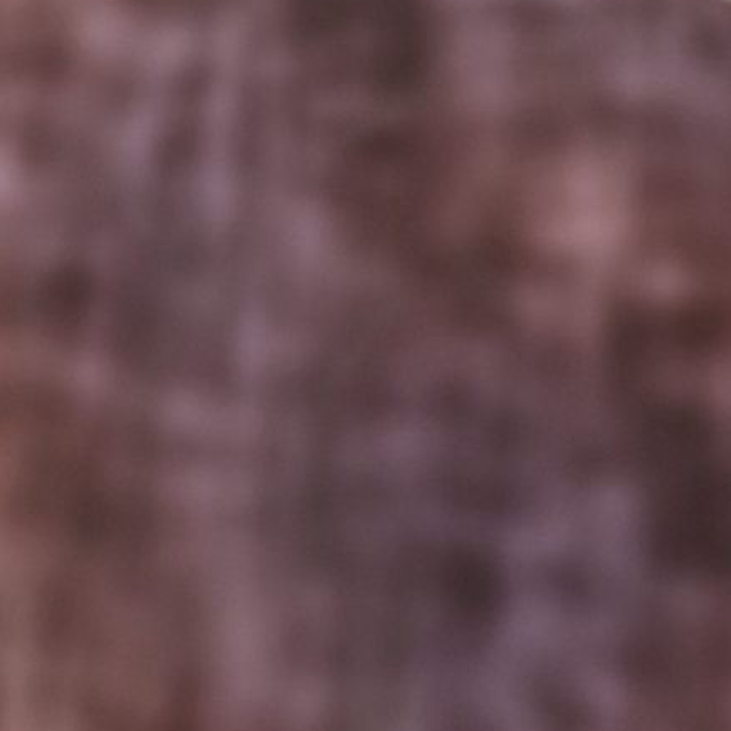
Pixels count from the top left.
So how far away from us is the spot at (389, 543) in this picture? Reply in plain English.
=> The estimated depth of the spot at (389, 543) from the camera is 109 millimeters.
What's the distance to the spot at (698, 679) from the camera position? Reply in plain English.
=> The spot at (698, 679) lies at roughly 108 millimeters from the camera.
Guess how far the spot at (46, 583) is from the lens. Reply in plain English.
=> Looking through the camera, the spot at (46, 583) is about 109 millimeters away.
